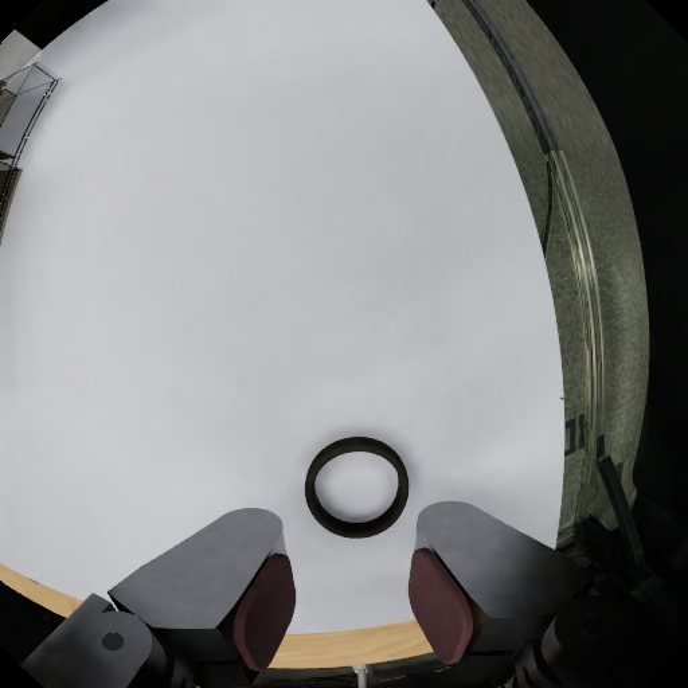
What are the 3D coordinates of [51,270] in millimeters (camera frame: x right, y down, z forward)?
(-158, -39, 114)

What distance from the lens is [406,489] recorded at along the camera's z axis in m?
0.114

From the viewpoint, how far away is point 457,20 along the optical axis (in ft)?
1.905

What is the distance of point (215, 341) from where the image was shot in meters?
0.118

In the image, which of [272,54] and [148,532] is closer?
[272,54]

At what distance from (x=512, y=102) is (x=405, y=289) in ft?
3.131

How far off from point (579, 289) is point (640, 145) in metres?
0.564

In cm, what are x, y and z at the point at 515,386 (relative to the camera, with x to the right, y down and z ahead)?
(7.3, 1.8, 11.9)

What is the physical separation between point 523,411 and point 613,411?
38.85 inches

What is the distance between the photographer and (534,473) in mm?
124

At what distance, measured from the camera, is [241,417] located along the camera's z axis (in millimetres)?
121

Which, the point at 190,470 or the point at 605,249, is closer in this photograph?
the point at 190,470

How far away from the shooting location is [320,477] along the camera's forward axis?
124 mm

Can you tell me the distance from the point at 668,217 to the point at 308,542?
1136 mm

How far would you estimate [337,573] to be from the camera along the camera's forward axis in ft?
0.427

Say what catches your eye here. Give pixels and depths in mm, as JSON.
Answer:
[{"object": "dark ring", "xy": [311, 499], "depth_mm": 115}]

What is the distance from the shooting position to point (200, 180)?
11.1 centimetres
